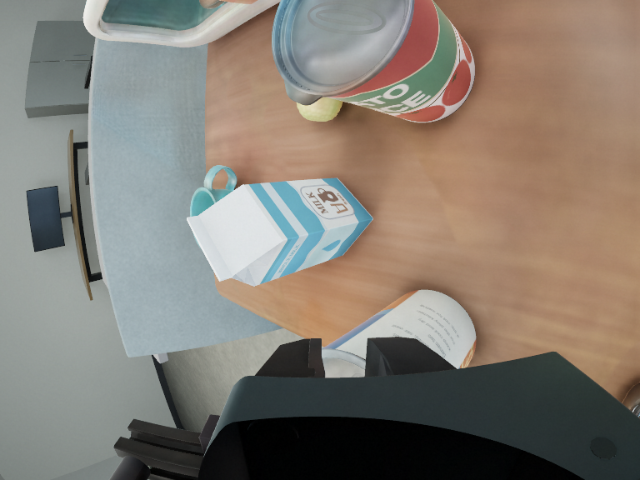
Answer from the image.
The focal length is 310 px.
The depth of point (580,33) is 3.4in.
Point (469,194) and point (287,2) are 5.0in apart.
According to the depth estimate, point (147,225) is 15.9in from the camera.
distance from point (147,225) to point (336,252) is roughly 13.3in
